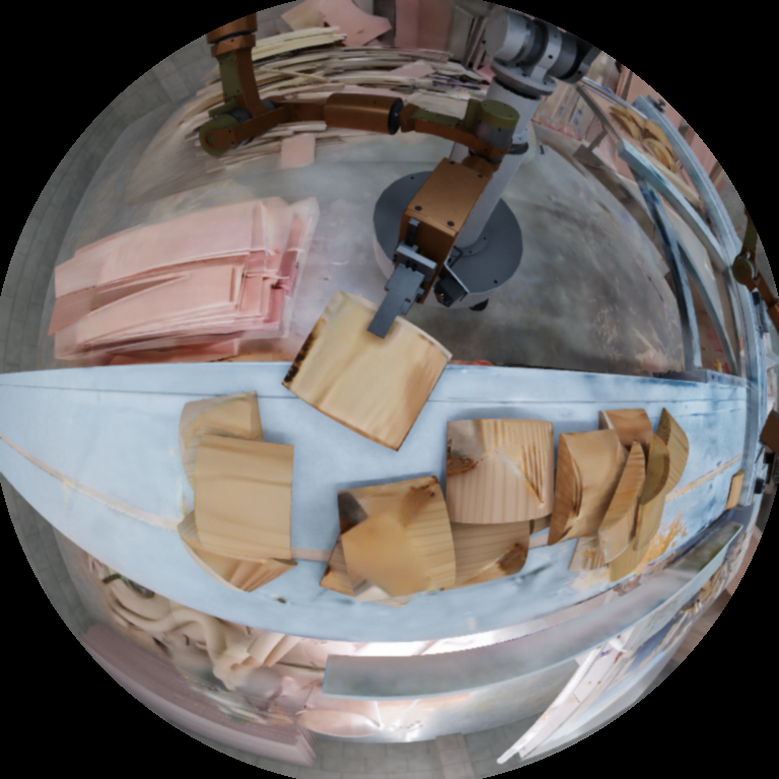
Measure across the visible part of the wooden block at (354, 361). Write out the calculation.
Real size ≈ 12.7 cm
Endpoints: (308, 335), (425, 402)
Size in the image = √((425 − 308)² + (402 − 335)²) = 135 px
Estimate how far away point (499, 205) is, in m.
0.81
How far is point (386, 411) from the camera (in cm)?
23.8
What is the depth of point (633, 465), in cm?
21.2
